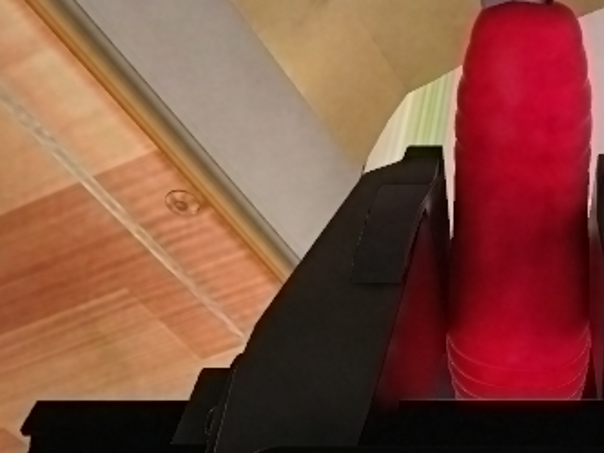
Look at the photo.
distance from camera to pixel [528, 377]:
12 centimeters
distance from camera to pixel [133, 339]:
24 centimeters
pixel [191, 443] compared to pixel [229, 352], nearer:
pixel [191, 443]
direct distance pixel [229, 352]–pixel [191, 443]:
15 centimeters
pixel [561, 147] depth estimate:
9 centimeters
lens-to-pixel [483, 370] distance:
12 centimeters
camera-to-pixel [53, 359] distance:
25 centimeters
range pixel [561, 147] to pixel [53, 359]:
19 centimeters
